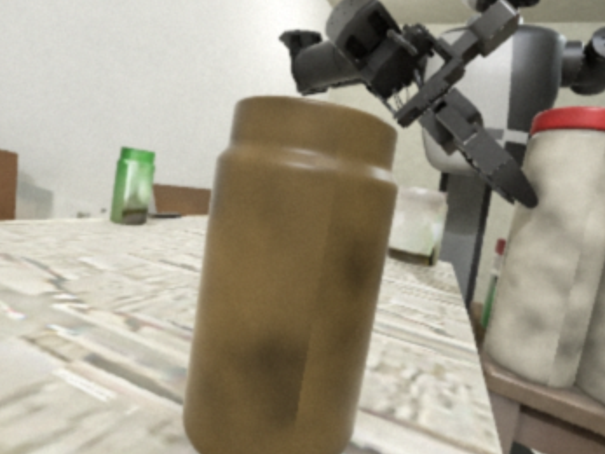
At what distance from the camera does the green container @ [133, 175] appear?
[a] 978 mm
[b] 1658 mm
[c] 340 mm
[d] 577 mm

d

I want the one farther from the camera, the point at [18, 426] or the jar @ [586, 149].
[a] the point at [18, 426]
[b] the jar @ [586, 149]

b

Distance of the point at [590, 116] from the lens?
[a] 275 mm
[b] 183 mm
[c] 122 mm
[d] 412 mm

a

between the point at [557, 152] and the point at [393, 238] which is further from camera
[a] the point at [393, 238]
[b] the point at [557, 152]

a

What's the camera's distance to the point at [37, 353]?
[a] 423 mm
[b] 201 mm

b

Distance between the jar @ [586, 149] and the green container @ [133, 175] please
[a] 626 mm
[b] 327 mm

a

